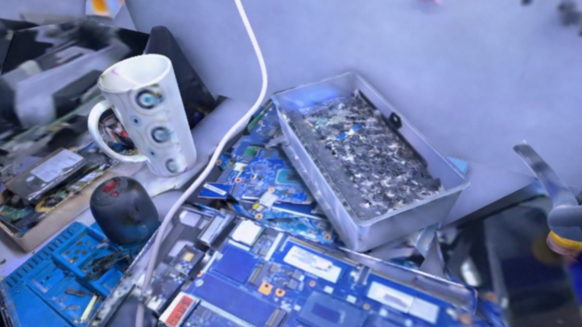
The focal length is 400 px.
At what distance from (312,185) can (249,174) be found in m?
0.08

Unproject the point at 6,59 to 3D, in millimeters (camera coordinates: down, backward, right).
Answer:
(-134, -505, -364)

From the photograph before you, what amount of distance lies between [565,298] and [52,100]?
65.0 cm

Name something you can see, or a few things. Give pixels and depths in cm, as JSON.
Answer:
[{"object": "silver hard drive", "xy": [55, 171], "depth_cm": 53.3}, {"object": "grey screw tray", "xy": [291, 98], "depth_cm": 49.4}, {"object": "parts box", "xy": [65, 211], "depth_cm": 50.6}, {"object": "black dome gadget", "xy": [127, 210], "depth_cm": 43.6}, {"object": "white patterned mug", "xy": [132, 91], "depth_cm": 44.6}]

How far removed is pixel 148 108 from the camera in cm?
46.8

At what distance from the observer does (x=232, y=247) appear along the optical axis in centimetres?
38.4

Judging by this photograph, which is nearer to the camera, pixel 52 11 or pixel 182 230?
pixel 182 230

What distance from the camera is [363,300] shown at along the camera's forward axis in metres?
0.34

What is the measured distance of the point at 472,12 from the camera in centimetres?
38.9

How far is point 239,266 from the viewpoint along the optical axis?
37.0 cm

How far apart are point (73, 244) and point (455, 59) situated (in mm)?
491

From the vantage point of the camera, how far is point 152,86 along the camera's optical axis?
17.89 inches

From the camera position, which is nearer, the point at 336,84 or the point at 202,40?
the point at 336,84

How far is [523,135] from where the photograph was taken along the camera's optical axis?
0.44 metres

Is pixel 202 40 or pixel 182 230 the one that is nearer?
pixel 182 230

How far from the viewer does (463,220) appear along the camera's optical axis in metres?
0.41

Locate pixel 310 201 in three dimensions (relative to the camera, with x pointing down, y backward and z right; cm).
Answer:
(4.2, -44.2, 2.1)

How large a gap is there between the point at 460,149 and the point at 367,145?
0.447ft
